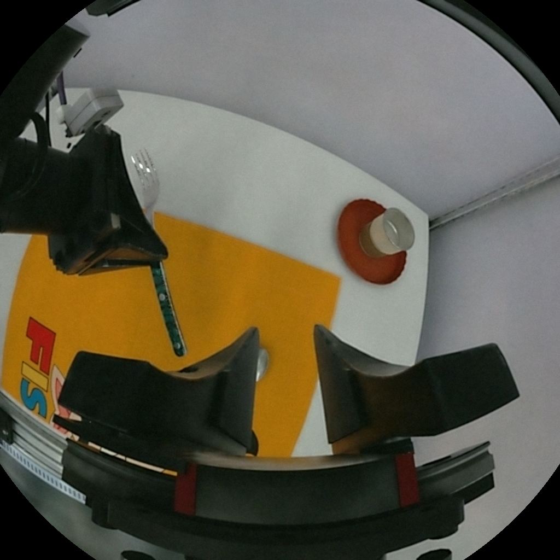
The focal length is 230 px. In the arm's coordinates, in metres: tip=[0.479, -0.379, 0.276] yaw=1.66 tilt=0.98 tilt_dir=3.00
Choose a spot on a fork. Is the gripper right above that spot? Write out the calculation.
Fork: pixel (158, 267)
Spot straight below the gripper: (240, 321)
Offset right in the picture: about -0.095 m
Offset up in the picture: about 0.048 m
Picture right, in the arm's axes = (cos(yaw), sin(yaw)) = (cos(1.66), sin(1.66)) = (-0.089, 0.996)
Picture up, in the arm's axes = (-sin(yaw), cos(yaw)) = (-0.996, -0.089)
Move = offset right * picture right + offset up * picture up = -0.095 * (-0.089, 0.996) + 0.048 * (-0.996, -0.089) = (-0.039, -0.099) m
New position = tip + move = (0.479, -0.379) + (-0.039, -0.099) = (0.440, -0.478) m
Distance to move = sqrt((-0.039)^2 + (-0.099)^2) = 0.106 m
Lined up (within 0.02 m)? 0.106 >= 0.02, so no
